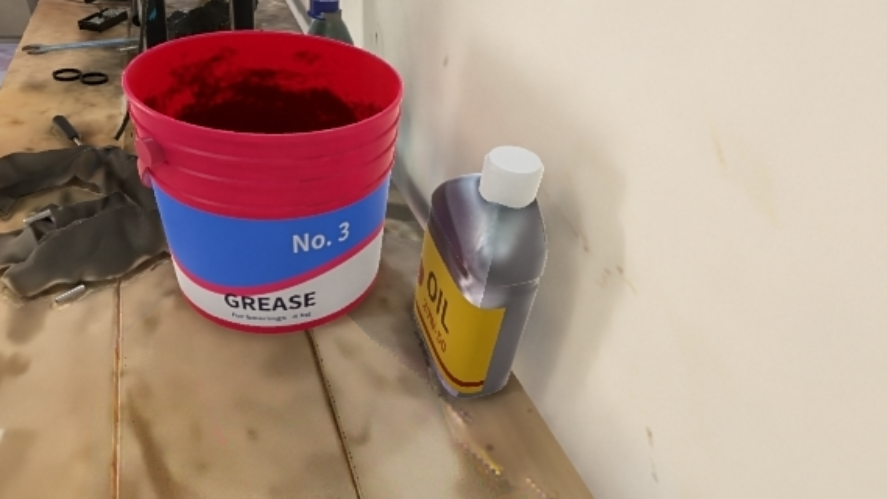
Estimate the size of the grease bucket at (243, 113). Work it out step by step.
True span ≈ 26.7 cm
Edges: (262, 31), (262, 333)
Span in the image = 333 - 31 = 302 px
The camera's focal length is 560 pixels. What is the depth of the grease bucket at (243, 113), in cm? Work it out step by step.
Depth = focal length × true span / span in the image = 560 × 26.7 / 302 = 49.5 cm
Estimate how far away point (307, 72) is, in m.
0.528
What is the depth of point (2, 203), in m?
0.539
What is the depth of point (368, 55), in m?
0.497
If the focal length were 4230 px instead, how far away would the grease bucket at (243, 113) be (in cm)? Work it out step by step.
Depth = focal length × true span / span in the image = 4230 × 26.7 / 302 = 374.0 cm
